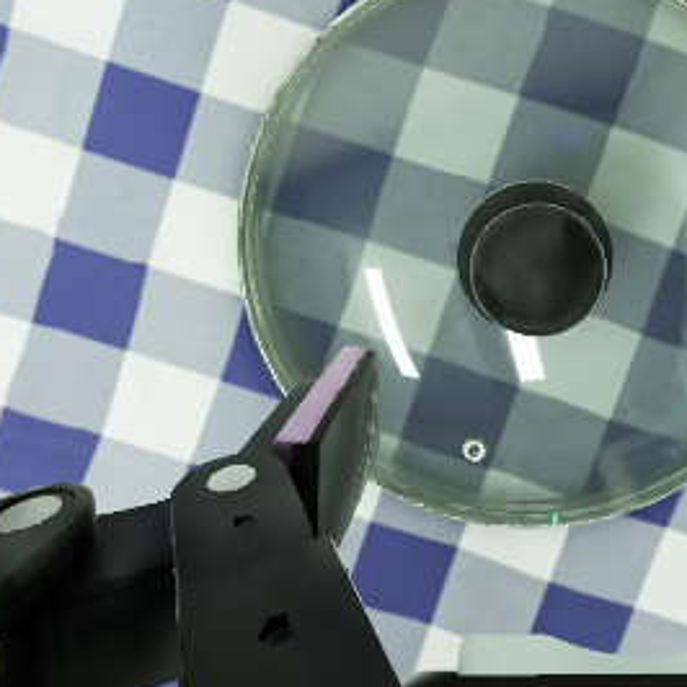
Input: How far from the camera would you say point (597, 282) is, in cm? Number only.
Output: 16.1
Input: In this image, which is closer: point (169, 218) or the glass pot lid located at (548, 311)?
Output: glass pot lid located at (548, 311)
Input: If you stretched a string from the glass pot lid located at (548, 311) straight to point (96, 582), how long would it be, in cm? Number only.
Output: 13.2
Input: Between point (78, 406) and point (96, 582), which is nearer the lens?
Output: point (96, 582)
Input: Does the camera see point (548, 667) from a shorter distance than point (171, 419)? Answer yes or no.
Output: yes
Input: At what distance from the camera does point (510, 592) appear, in cm? Number only.
Output: 27.8
